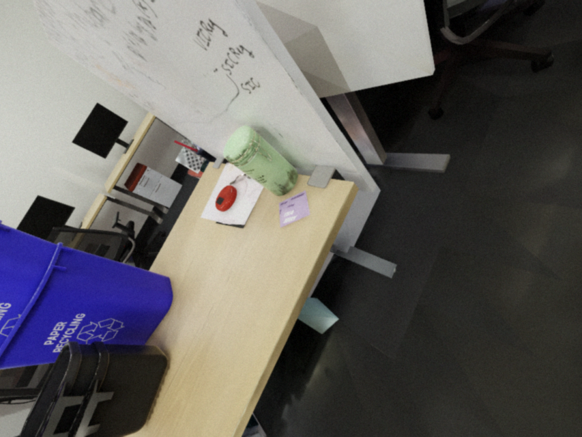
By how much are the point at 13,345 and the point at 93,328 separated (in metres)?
0.13

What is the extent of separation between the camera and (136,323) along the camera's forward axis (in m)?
0.63

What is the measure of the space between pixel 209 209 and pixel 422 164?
3.409 feet

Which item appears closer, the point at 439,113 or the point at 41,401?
the point at 41,401

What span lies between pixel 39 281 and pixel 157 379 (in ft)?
1.15

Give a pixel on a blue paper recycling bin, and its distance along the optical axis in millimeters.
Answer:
(138, 303), 605 millimeters

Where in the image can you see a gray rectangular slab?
(325, 177)

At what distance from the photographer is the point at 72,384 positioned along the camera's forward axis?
1.376ft

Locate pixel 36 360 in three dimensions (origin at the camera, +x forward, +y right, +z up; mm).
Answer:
(512, -612, -339)

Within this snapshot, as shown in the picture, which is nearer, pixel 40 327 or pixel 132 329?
pixel 40 327

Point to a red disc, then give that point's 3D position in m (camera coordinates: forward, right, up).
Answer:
(221, 201), at (0.700, -0.225, 0.061)

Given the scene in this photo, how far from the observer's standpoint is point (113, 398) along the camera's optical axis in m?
0.47

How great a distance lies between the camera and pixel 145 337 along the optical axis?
2.210 feet

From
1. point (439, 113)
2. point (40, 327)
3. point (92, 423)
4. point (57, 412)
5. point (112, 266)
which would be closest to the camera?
point (57, 412)

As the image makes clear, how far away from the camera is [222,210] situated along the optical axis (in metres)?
0.69

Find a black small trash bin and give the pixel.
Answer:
(69, 392)

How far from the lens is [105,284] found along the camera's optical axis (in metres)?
0.55

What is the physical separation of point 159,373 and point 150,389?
3.6 cm

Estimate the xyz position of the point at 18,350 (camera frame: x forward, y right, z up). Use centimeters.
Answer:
(47.8, -61.3, -29.4)

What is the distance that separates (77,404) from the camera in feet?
1.36

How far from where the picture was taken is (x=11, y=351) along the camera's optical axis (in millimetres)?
470
